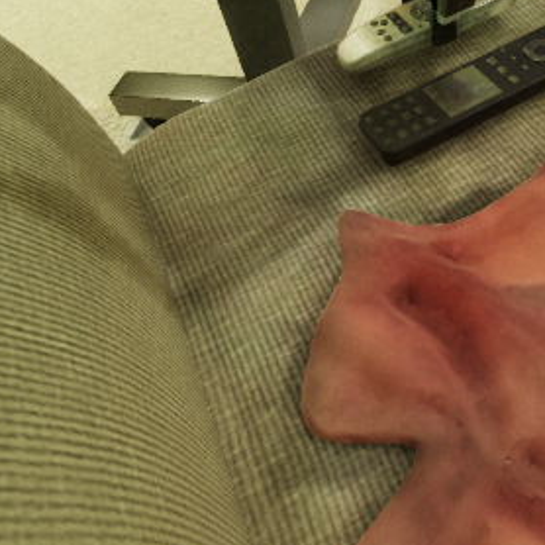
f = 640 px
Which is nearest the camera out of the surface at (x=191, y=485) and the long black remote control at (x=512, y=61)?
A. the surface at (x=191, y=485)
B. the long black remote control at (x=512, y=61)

A

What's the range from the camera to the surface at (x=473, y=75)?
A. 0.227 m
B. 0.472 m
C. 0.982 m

B

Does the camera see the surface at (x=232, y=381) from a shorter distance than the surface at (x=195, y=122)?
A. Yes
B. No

A

